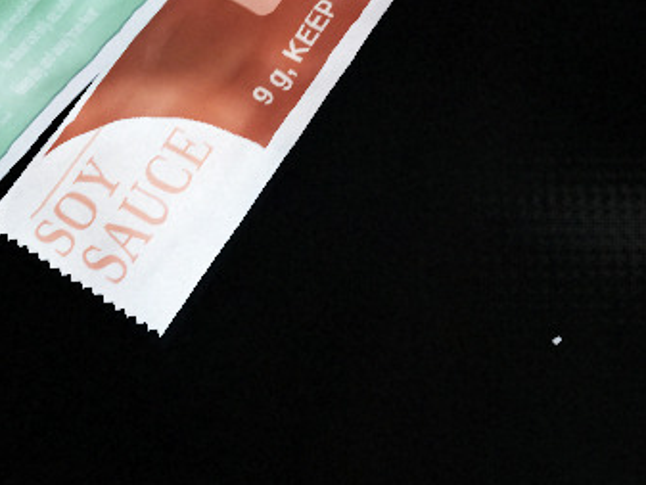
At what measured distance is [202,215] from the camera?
338 millimetres

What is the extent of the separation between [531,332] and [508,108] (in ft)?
0.136

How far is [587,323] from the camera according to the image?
0.334 m

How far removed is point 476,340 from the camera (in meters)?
0.333

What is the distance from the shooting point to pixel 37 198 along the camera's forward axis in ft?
1.116

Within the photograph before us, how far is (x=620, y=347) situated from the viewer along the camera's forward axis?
0.333m

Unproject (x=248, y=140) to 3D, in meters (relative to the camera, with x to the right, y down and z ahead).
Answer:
(-0.013, -0.017, 0.344)

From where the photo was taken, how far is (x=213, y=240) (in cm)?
33.6

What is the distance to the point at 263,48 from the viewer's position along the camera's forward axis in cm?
35.1

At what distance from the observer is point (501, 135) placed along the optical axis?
13.71 inches

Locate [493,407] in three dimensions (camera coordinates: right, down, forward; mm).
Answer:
(27, 26, 328)

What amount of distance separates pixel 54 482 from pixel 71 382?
0.056 ft
